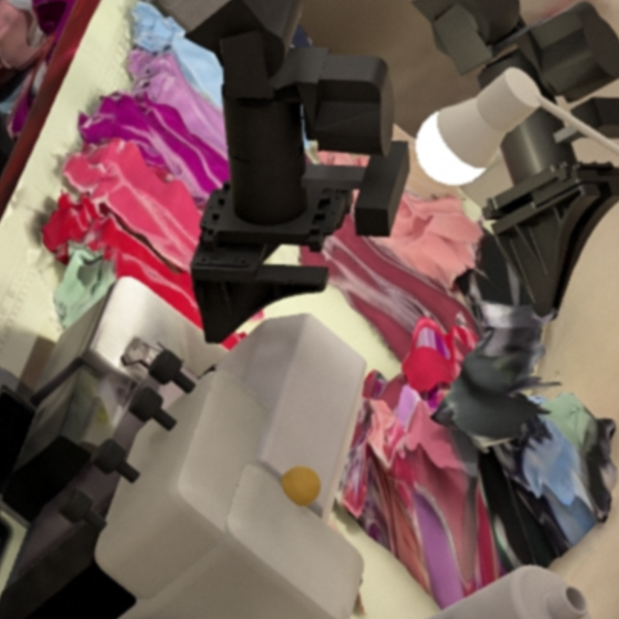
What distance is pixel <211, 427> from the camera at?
9.3 feet
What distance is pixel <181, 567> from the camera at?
9.2 feet
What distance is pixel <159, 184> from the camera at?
11.0 feet
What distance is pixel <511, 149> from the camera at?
10.6 feet
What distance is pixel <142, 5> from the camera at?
11.6 feet
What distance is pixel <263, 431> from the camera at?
9.5 feet
